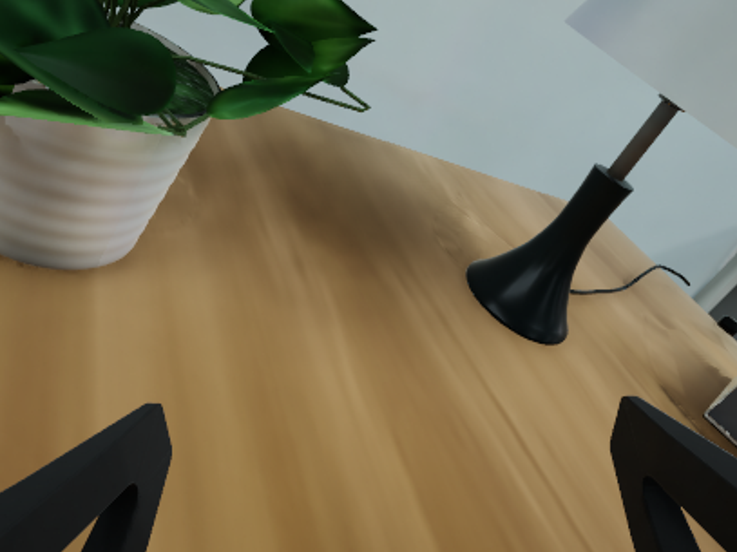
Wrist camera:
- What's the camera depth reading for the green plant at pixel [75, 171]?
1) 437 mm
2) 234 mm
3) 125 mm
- 2
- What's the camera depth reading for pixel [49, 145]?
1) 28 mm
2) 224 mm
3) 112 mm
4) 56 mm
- 2
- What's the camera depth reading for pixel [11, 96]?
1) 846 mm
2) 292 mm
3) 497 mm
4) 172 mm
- 4
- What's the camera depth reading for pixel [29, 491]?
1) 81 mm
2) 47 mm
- 1
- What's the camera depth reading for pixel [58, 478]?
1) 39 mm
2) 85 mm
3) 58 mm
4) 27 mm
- 2
